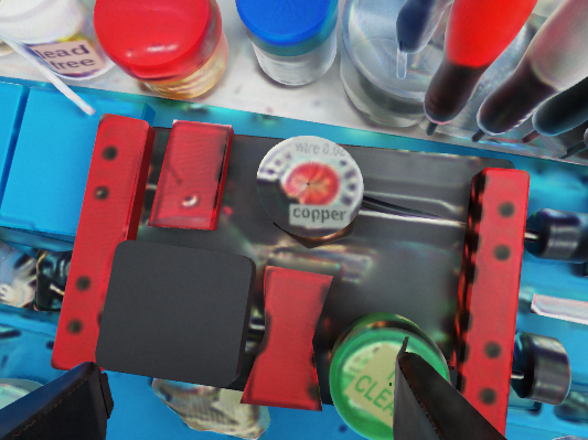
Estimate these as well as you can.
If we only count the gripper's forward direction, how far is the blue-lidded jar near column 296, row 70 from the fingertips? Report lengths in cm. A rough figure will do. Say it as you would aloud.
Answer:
nine centimetres
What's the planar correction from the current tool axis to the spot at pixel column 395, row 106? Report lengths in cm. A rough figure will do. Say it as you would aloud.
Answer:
right: four centimetres, up: four centimetres
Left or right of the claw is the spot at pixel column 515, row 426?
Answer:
right
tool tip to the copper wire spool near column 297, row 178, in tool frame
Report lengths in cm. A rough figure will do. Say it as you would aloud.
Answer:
right: one centimetre, up: two centimetres, forward: five centimetres
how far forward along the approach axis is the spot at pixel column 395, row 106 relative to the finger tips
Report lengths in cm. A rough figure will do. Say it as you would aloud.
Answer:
eight centimetres
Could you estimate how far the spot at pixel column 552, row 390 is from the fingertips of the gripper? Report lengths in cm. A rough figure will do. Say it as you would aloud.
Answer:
nine centimetres
